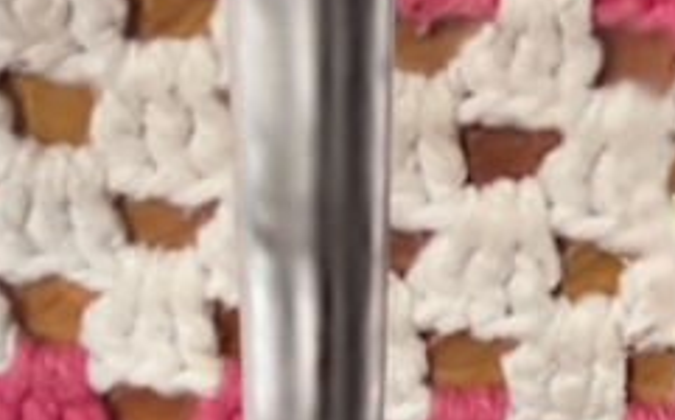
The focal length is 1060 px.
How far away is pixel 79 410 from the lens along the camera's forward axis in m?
0.143

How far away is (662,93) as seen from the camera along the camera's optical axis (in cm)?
13.0

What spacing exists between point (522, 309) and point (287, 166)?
0.297 ft

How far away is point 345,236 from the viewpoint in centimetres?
5.9

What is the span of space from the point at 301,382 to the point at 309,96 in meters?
0.018

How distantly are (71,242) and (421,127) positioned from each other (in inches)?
1.81

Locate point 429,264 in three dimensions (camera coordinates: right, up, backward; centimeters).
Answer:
(1.2, -0.7, -13.8)

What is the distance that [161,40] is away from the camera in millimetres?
125

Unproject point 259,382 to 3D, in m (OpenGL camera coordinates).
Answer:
(-0.005, -0.010, -0.064)

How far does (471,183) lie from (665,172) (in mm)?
25

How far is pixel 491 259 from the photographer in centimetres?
13.8

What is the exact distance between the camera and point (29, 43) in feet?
0.399

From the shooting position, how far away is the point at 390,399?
0.145m

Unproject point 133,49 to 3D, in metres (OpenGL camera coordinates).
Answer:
(-0.024, 0.019, -0.123)

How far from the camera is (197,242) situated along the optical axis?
13.6 cm

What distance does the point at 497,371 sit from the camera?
0.147 m
